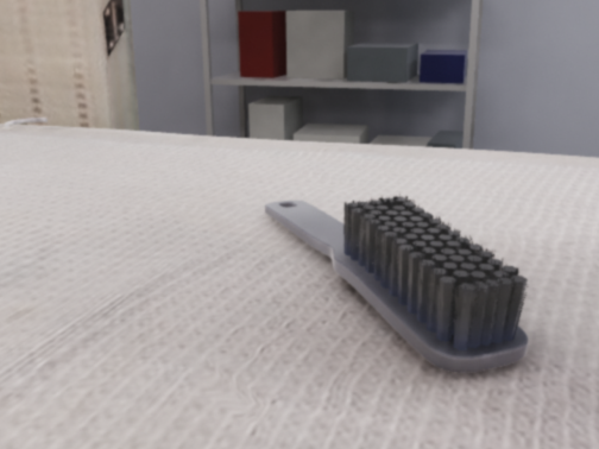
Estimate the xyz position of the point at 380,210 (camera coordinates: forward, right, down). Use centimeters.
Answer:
(29.5, 3.4, -0.6)

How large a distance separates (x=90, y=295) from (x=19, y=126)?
0.479 meters

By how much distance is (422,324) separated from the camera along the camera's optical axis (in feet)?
0.819

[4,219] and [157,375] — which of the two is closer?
[157,375]

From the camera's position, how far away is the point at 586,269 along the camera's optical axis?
32.5 centimetres

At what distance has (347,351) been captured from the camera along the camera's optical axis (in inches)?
9.83

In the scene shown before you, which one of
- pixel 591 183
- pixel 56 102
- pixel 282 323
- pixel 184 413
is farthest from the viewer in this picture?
pixel 56 102

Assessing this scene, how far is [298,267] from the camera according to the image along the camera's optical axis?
33.0 cm

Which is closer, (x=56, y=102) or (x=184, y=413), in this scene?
(x=184, y=413)

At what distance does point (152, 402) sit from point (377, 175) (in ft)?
1.040

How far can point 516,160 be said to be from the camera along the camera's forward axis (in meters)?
0.548

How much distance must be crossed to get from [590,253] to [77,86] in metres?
0.634

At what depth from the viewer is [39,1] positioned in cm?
80.1

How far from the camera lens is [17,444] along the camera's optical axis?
199mm

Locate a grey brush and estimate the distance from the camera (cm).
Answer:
(413, 267), 25.0 cm

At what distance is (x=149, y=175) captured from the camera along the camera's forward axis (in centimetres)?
51.4

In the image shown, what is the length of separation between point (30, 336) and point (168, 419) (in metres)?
0.081

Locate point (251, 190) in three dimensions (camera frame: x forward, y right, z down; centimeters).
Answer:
(46.9, -3.1, -2.2)
